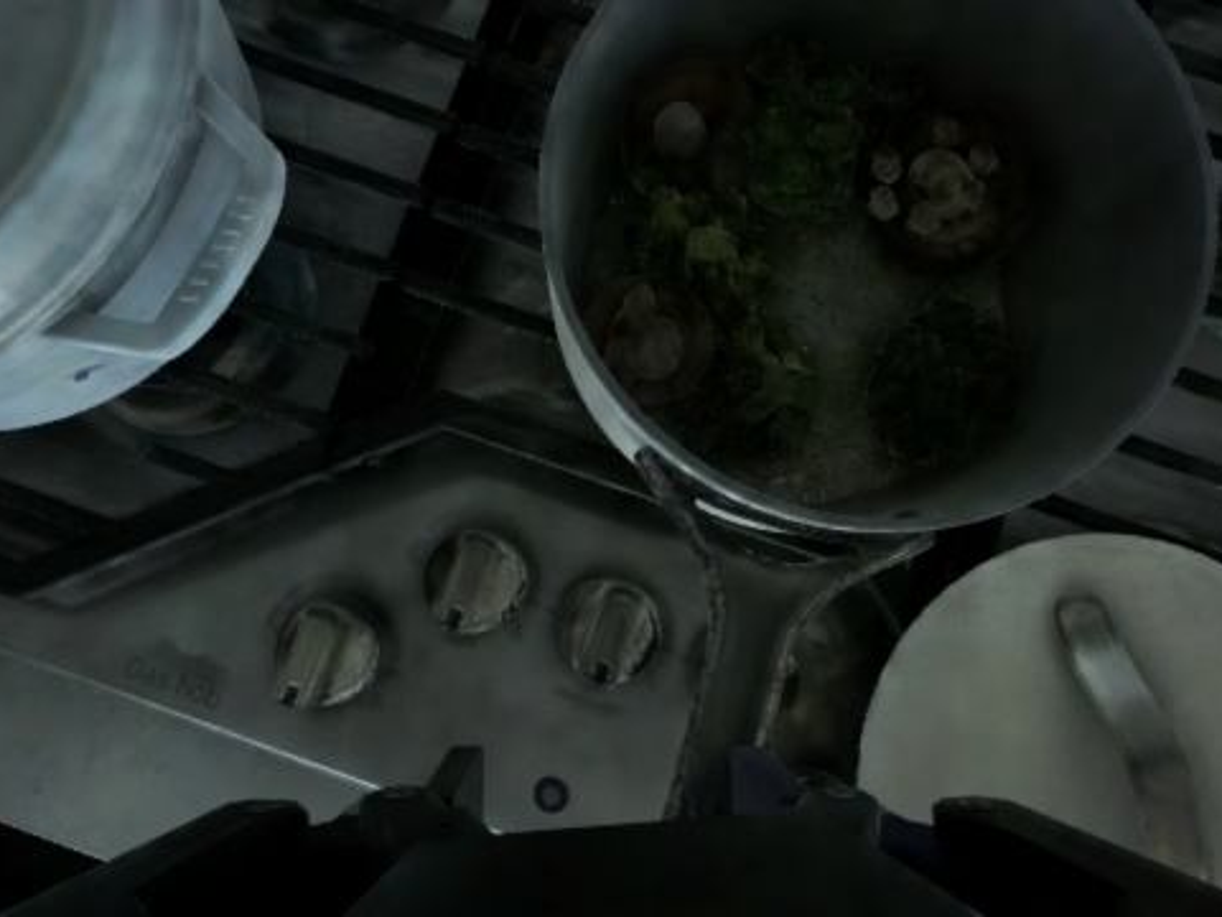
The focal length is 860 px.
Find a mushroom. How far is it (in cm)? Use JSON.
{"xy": [945, 156], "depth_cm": 31.2}
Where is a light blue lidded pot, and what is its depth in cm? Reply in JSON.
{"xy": [197, 268], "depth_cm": 25.5}
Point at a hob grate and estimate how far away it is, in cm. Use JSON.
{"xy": [268, 485], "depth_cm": 35.1}
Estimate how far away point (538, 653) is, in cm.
38.2
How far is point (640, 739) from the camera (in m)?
0.38
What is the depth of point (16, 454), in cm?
41.2
